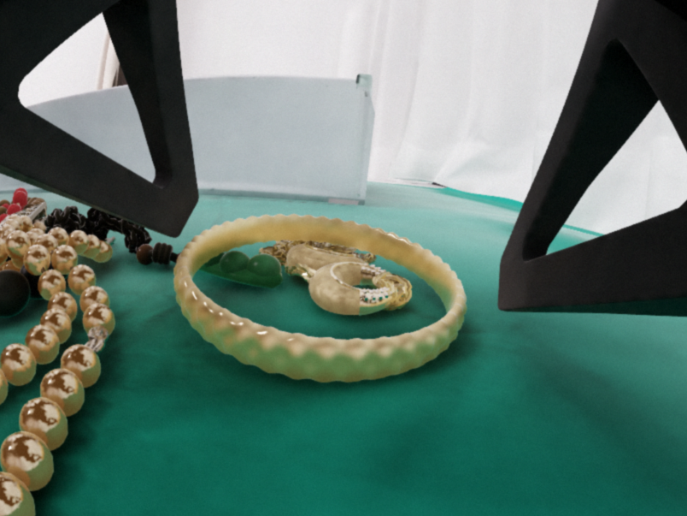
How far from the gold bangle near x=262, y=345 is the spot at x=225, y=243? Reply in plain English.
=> The segment joining the spot at x=225, y=243 and the gold bangle near x=262, y=345 has a length of 0.050 meters.
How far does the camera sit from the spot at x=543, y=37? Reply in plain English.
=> From where the picture was taken, the spot at x=543, y=37 is about 0.395 meters away.
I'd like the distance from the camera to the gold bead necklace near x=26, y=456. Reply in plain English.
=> From the viewpoint of this photo, the gold bead necklace near x=26, y=456 is 0.025 meters away.
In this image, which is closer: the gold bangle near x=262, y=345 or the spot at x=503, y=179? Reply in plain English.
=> Weighing the gold bangle near x=262, y=345 against the spot at x=503, y=179 for camera distance, the nearer is the gold bangle near x=262, y=345.
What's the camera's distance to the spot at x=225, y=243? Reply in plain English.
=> The distance from the camera to the spot at x=225, y=243 is 0.097 meters.
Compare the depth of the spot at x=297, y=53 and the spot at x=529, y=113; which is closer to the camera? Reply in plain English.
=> Looking at the spot at x=297, y=53 and the spot at x=529, y=113, what sits nearer the lens is the spot at x=529, y=113.
